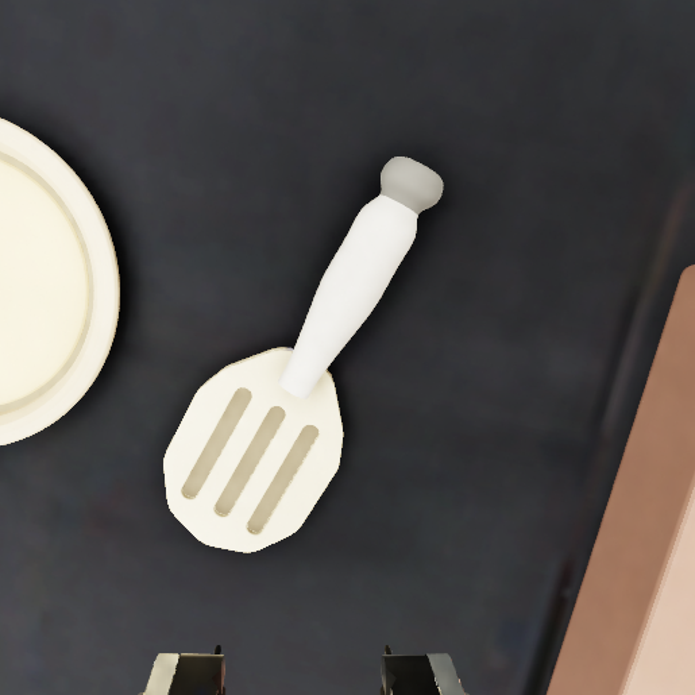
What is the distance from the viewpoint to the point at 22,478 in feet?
0.657

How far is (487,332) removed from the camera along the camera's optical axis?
201 mm

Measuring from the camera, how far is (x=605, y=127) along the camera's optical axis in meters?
0.187

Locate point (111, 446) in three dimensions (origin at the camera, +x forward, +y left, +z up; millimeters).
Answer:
(200, 98, -40)

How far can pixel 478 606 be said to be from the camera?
226mm

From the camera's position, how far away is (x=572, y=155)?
0.188 metres

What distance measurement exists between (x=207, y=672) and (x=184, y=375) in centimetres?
11.2

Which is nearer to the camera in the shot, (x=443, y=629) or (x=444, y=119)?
(x=444, y=119)

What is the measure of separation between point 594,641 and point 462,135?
0.648 feet

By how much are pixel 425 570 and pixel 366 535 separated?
29 millimetres

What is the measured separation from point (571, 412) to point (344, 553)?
0.354ft

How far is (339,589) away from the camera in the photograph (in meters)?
0.221

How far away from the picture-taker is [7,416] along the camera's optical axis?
184 mm

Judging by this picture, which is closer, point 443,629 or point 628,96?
point 628,96

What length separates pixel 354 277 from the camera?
17.1 cm

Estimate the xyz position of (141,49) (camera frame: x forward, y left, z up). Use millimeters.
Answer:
(168, 76, 110)

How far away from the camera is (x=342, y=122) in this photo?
17.9cm

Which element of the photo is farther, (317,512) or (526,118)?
(317,512)

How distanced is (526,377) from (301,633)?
0.473ft

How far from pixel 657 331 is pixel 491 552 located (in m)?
0.109

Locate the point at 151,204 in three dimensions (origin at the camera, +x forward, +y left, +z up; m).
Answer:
(0.180, 0.076, 0.055)
